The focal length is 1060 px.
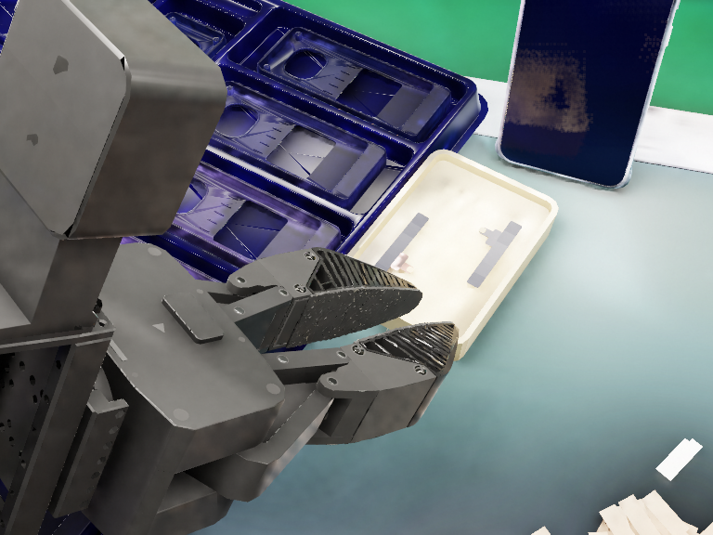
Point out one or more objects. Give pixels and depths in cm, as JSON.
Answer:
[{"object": "dark phone", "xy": [601, 110], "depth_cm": 51.7}, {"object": "heaped strip", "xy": [633, 507], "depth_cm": 44.1}]

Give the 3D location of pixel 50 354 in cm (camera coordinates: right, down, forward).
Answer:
(-8.2, 2.3, 28.7)

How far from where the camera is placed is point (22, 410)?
30.0cm

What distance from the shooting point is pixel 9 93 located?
0.806 ft

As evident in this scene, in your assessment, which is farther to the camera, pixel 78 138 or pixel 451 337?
pixel 451 337

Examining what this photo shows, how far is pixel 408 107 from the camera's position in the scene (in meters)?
0.57

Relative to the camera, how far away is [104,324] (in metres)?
0.27

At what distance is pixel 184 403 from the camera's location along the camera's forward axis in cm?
29.9

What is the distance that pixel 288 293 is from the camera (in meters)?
0.39

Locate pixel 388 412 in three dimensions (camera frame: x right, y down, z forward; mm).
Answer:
(11, 52, 380)

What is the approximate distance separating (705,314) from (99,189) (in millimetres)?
352

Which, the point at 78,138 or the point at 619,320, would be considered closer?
the point at 78,138

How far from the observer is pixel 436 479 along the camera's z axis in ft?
1.50

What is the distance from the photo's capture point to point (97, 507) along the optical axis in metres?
0.32

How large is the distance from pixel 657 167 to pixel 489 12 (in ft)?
0.49

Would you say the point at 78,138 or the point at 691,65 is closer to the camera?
the point at 78,138

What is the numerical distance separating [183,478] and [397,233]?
220 millimetres

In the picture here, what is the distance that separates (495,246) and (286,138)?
5.26 inches
